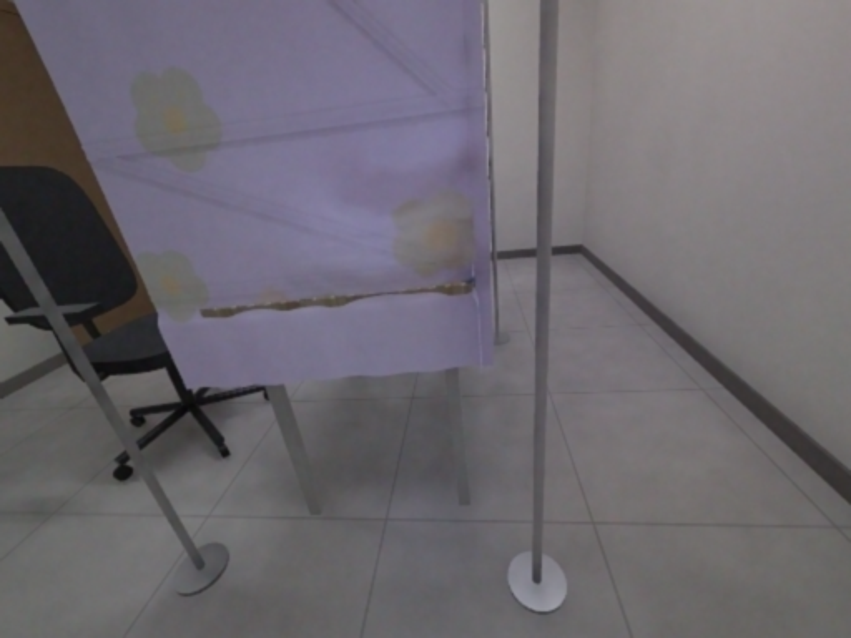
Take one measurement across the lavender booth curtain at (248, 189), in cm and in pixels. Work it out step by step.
True size ≈ 74.6 cm
Edges: (104, 194), (488, 183)
Size in the image = √((488 - 104)² + (194 - 183)²) = 384 px
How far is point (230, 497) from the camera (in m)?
1.258
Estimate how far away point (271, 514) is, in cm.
117.8
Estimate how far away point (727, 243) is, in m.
1.433
